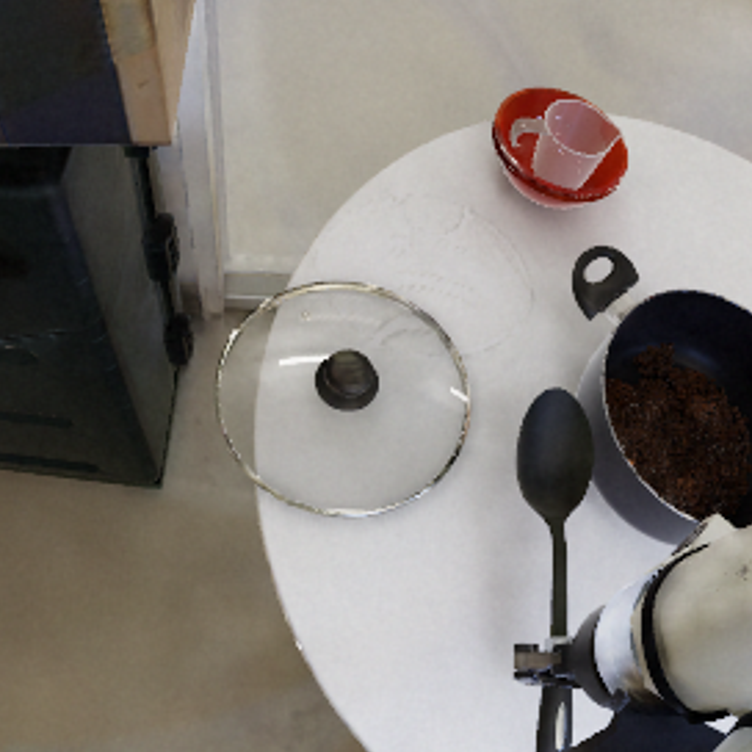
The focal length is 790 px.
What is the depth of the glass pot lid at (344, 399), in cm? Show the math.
Physical size ≈ 24.7 cm
Edge pixels: (212, 399), (470, 399)
Apparent size = 470 - 212 = 258 px
Depth = focal length × physical size / apparent size = 790 × 24.7 / 258 = 75.6 cm
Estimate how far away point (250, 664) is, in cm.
132.9
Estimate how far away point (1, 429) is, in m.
1.22
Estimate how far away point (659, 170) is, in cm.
90.1
